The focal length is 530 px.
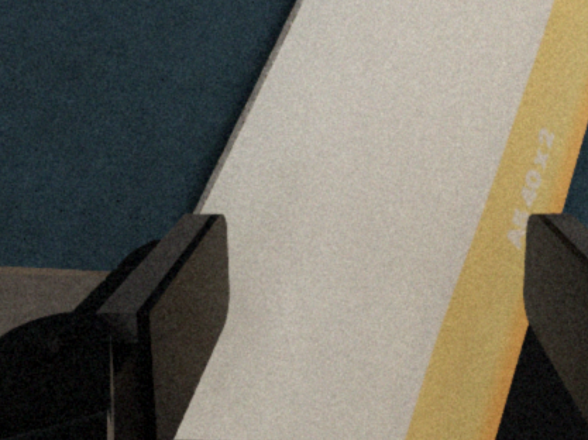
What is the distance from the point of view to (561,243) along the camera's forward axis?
3.31 inches

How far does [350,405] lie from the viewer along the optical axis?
20.0 cm

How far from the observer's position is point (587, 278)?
7.6cm

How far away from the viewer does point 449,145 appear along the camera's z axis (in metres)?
0.195

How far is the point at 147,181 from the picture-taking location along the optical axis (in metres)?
0.155

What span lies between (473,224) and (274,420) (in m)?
0.099

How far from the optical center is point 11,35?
130 millimetres

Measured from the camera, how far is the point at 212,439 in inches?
7.03

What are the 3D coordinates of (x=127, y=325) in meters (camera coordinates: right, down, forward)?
(-0.020, 0.011, 0.073)

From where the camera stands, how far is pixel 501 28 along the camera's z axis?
194mm

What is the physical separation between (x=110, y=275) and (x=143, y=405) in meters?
0.022

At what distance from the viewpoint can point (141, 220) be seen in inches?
6.23

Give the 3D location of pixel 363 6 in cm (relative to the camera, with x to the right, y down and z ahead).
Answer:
(2.3, -7.2, 16.4)

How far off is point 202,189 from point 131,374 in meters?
0.096

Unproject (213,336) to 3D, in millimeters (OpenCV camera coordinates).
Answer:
(-13, 18, 103)
